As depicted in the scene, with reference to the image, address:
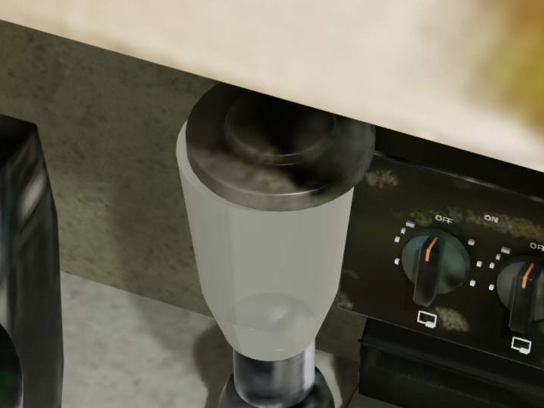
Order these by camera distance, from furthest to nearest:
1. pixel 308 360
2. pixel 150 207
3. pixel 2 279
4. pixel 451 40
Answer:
pixel 150 207 > pixel 308 360 > pixel 2 279 > pixel 451 40

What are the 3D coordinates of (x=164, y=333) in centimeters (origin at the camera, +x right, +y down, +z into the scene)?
(-9.0, 10.8, 247.4)

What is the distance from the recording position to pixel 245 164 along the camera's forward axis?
2093 mm

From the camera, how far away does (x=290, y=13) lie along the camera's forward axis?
1.774m

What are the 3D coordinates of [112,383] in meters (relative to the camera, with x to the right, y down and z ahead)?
(-0.130, 0.147, 2.434)

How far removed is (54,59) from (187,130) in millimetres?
266

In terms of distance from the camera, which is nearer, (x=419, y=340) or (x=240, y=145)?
(x=240, y=145)

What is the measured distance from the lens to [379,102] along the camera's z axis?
1.794m

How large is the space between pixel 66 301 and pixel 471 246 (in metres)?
0.474

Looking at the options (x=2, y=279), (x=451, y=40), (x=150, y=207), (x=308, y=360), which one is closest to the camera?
(x=451, y=40)

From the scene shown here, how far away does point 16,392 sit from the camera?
2.039 m

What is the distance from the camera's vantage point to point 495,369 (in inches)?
89.43

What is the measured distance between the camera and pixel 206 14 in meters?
1.801

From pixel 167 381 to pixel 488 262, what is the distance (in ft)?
1.272

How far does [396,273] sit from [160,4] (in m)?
0.443

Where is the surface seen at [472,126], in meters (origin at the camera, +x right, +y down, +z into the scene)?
(0.120, -0.046, 1.777)

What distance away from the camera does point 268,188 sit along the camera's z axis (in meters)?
2.077

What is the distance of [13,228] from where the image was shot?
6.829 feet

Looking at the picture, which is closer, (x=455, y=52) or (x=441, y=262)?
(x=455, y=52)

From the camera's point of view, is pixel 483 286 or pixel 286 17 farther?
pixel 483 286

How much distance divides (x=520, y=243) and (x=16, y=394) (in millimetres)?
380

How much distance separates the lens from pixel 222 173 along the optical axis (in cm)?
208.8

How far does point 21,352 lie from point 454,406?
1.165ft
